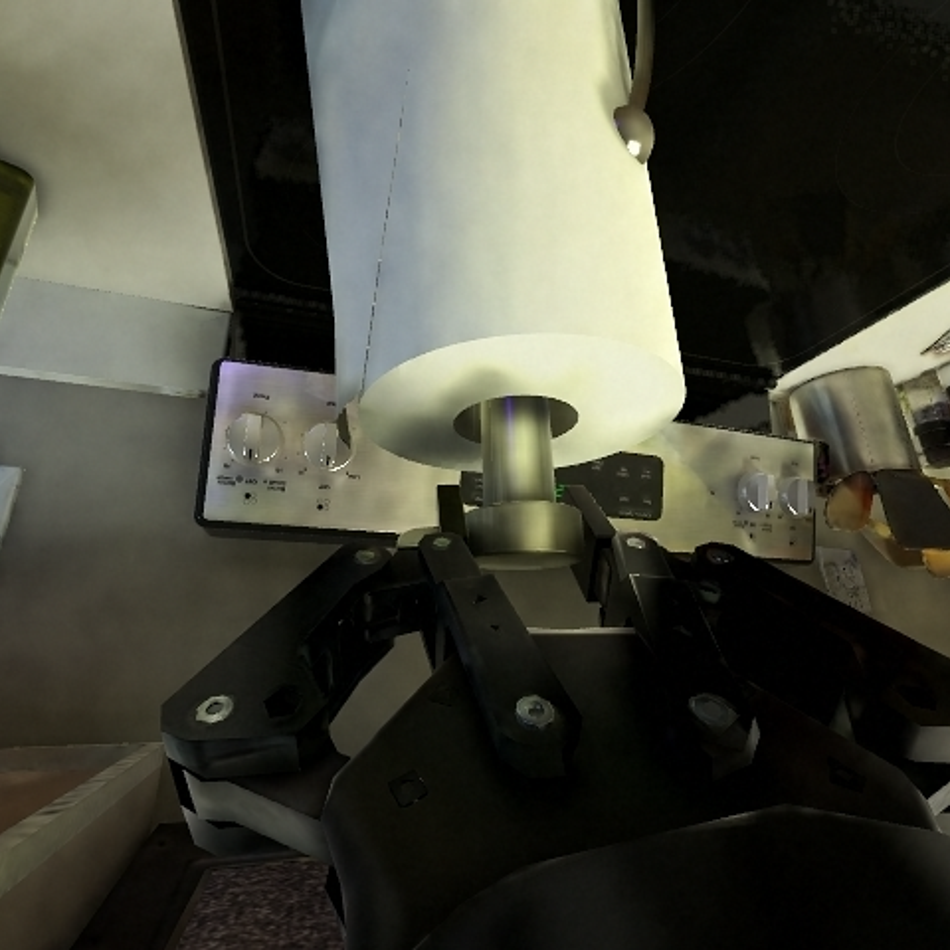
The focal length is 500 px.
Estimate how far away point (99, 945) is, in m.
0.284
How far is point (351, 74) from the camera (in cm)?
18.6
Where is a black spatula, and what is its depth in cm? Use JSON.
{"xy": [933, 523], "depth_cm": 57.8}
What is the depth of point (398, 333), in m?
0.129
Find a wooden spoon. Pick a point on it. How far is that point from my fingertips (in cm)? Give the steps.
Where the fingertips would meet: pixel (509, 509), depth: about 17.1 cm
Wooden spoon: pixel (850, 495), depth: about 62.1 cm
Forward = object depth - fingertip depth = 62.1 - 17.1 = 45.0 cm
Right of the fingertips: about 48.3 cm
Down from the fingertips: about 1.4 cm
Straight-line distance = sqrt(forward^2 + right^2 + down^2) = sqrt(45.0^2 + 48.3^2 + 1.4^2) = 66.0 cm
